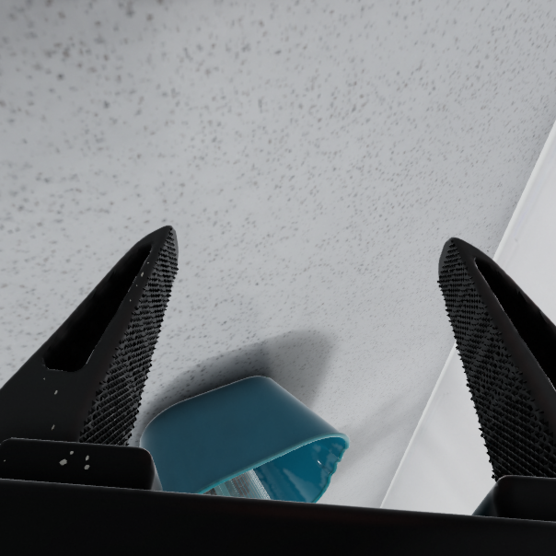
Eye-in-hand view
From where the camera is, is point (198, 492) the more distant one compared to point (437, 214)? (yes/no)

no

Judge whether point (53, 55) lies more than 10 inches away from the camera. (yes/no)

no

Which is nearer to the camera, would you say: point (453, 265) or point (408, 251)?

point (453, 265)

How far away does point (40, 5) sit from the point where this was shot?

about 6.4 inches

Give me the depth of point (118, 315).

about 3.6 inches

